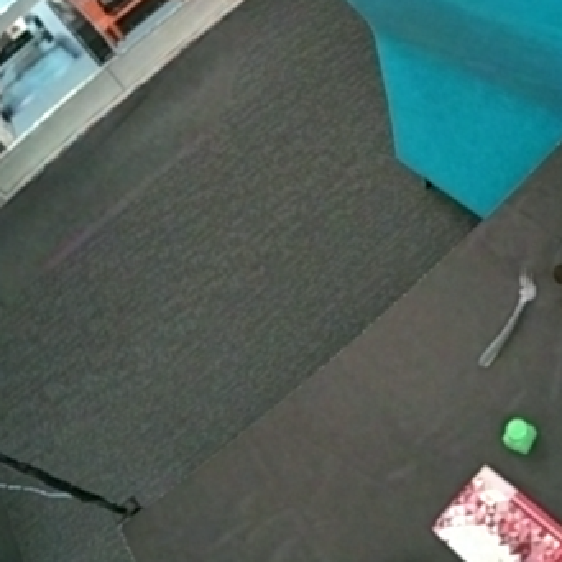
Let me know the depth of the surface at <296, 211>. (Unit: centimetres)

196 cm.

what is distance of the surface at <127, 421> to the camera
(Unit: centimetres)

183 cm.

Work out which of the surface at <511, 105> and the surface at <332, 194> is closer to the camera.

The surface at <511, 105>.

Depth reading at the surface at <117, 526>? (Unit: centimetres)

166 cm.

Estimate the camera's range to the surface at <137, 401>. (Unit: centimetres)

186 cm.

